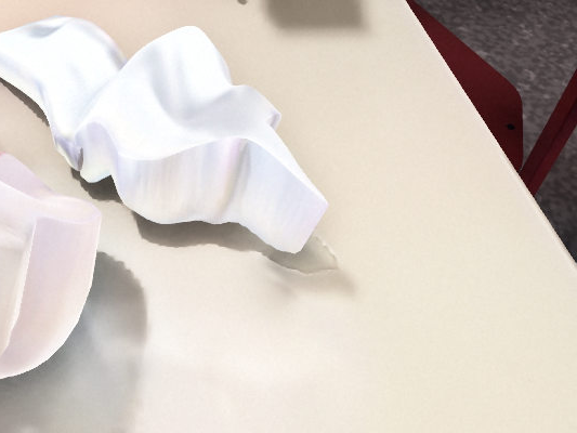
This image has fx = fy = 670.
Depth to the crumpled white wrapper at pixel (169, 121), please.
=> 13.9 centimeters
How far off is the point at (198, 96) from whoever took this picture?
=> 15.0 centimeters
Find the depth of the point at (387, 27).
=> 20.8 centimeters
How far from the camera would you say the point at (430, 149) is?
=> 17.6 centimeters
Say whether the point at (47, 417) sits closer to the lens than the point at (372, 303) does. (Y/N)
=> Y
